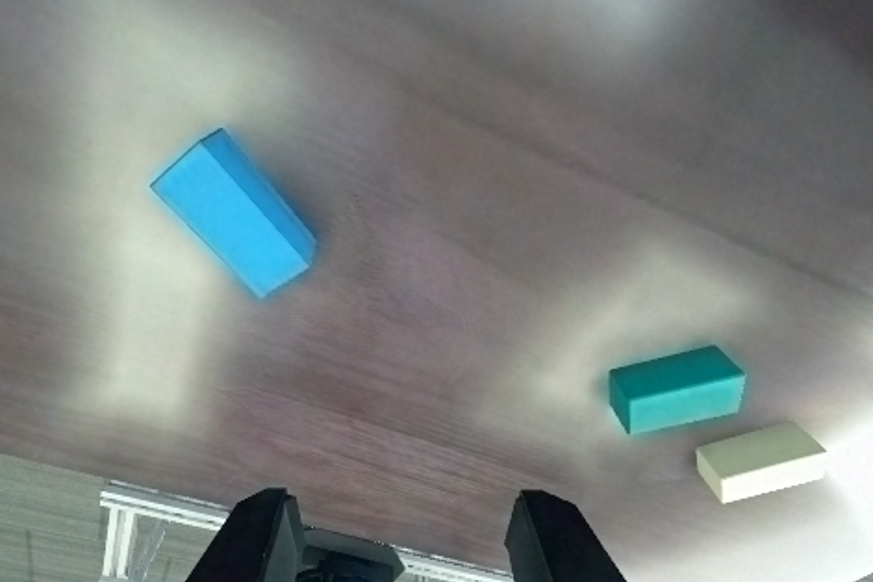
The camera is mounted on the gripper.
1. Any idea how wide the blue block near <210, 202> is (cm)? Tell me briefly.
Best guess: 3.8cm.
